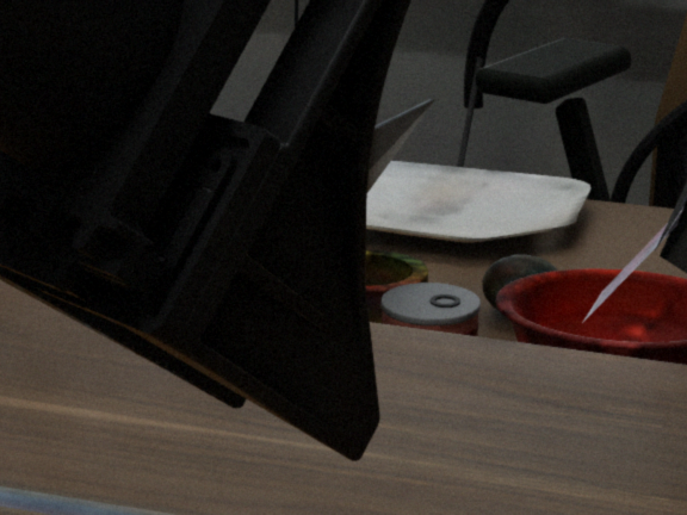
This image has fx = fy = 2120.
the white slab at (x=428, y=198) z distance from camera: 71.0 in
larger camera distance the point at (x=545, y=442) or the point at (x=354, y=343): the point at (x=545, y=442)
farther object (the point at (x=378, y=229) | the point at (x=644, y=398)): the point at (x=378, y=229)
